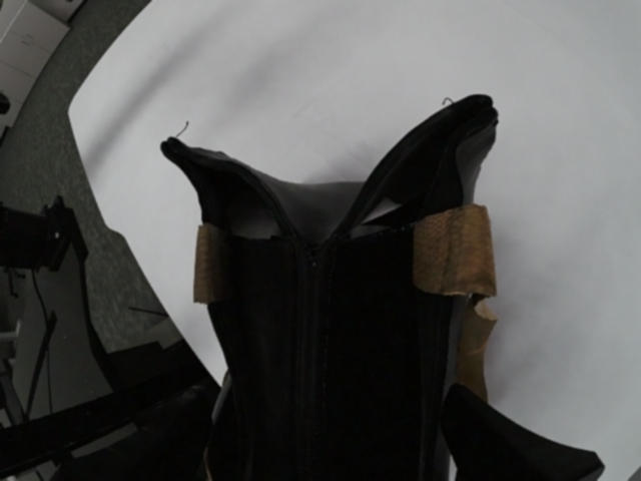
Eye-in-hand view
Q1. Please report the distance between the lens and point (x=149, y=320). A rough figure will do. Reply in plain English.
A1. Estimated at 122 centimeters.

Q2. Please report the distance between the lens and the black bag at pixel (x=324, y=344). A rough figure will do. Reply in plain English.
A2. Estimated at 8 centimeters.

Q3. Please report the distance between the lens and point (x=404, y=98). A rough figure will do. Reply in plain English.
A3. Estimated at 26 centimeters.

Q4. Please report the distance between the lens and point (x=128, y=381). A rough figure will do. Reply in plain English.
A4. Estimated at 53 centimeters.

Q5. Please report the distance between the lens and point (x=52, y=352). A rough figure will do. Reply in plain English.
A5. Estimated at 39 centimeters.

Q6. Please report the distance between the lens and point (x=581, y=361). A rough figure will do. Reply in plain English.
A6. Estimated at 19 centimeters.

